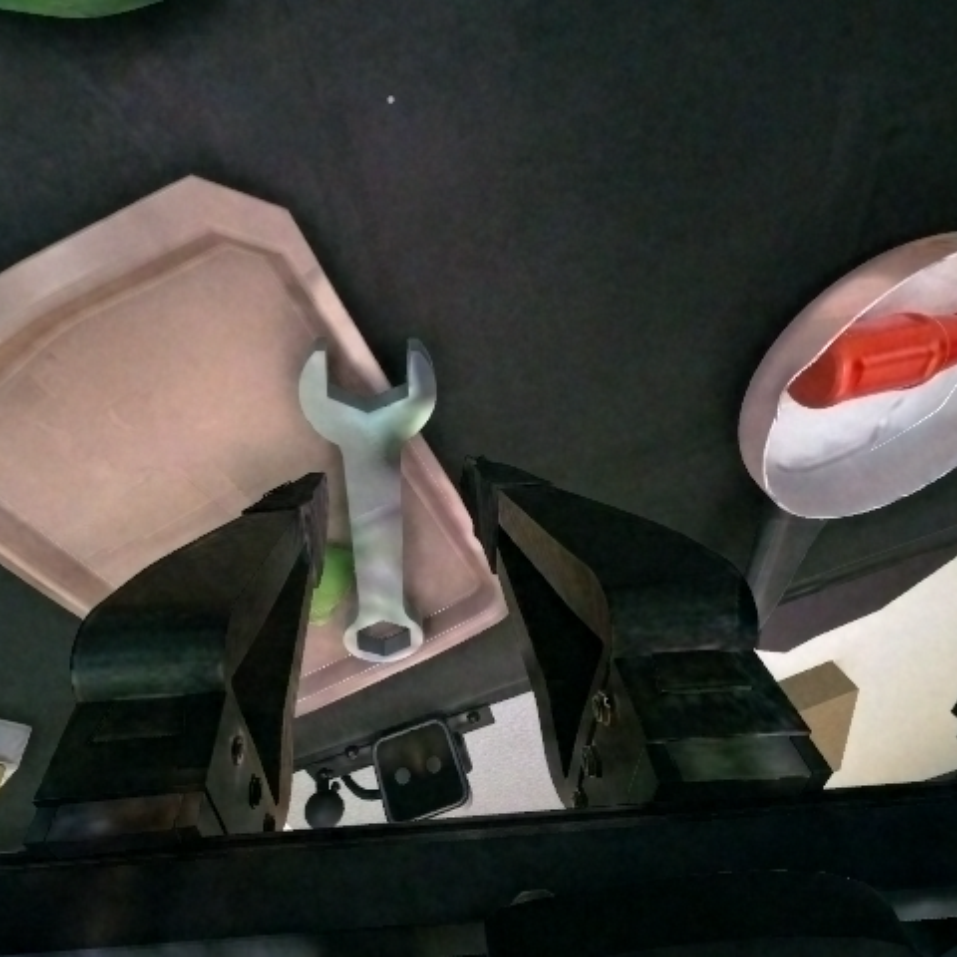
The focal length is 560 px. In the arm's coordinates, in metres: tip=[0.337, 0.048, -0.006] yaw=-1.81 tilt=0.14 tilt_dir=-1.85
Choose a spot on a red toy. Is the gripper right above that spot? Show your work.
Red toy: pixel (916, 359)
Going straight down, the gripper lands at: (363, 387)
Offset right in the picture ~ 0.192 m
Offset up in the picture ~ -0.006 m (as if seen from straight overhead; perspective puts the point's pixel above the landing spot)
Picture right, in the arm's axes = (cos(yaw), sin(yaw)) = (cos(-1.81), sin(-1.81)) = (-0.237, -0.972)
Picture up, in the arm's axes = (-sin(yaw), cos(yaw)) = (0.972, -0.237)
Move = offset right * picture right + offset up * picture up = 0.192 * (-0.237, -0.972) + (-0.006) * (0.972, -0.237) = (-0.051, -0.185) m
Goal = tip + move = (0.337, 0.048) + (-0.051, -0.185) = (0.286, -0.137) m
Length of the move = sqrt((-0.051)**2 + (-0.185)**2) = 0.192 m
Lined up (within 0.02 m)? 0.192 >= 0.02, so no
